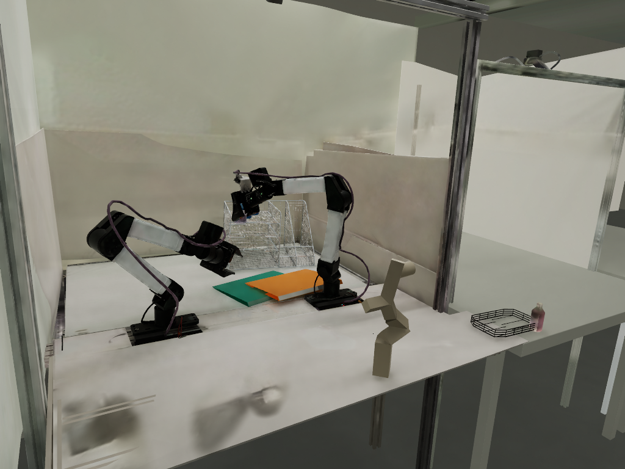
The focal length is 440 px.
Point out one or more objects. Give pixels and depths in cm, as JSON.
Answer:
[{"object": "white wire desk organizer", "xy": [279, 223], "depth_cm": 196.4}, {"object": "orange folder", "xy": [302, 278], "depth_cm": 180.6}, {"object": "green folder", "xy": [238, 295], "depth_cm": 164.7}]

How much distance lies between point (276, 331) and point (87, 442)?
24.40 inches

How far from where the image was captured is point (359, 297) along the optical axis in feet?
5.42

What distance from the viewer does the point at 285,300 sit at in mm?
1653

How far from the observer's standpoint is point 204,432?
3.093 ft

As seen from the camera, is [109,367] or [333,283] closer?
[109,367]

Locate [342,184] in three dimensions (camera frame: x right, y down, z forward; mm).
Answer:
(108, -178, 1588)

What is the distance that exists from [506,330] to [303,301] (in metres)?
0.69

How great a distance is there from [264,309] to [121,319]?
469 millimetres

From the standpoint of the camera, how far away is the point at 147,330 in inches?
53.08

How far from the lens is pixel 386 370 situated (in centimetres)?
116.7

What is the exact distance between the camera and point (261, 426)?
0.97m

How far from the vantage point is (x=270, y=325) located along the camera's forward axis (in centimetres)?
144.1

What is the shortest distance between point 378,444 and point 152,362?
1.23 meters

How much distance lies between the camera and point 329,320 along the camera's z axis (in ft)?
4.90

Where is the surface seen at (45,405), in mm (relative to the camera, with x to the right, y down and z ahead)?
(-603, 386, 1002)

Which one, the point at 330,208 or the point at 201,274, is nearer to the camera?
the point at 330,208

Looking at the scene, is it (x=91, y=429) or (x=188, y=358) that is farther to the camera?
(x=188, y=358)
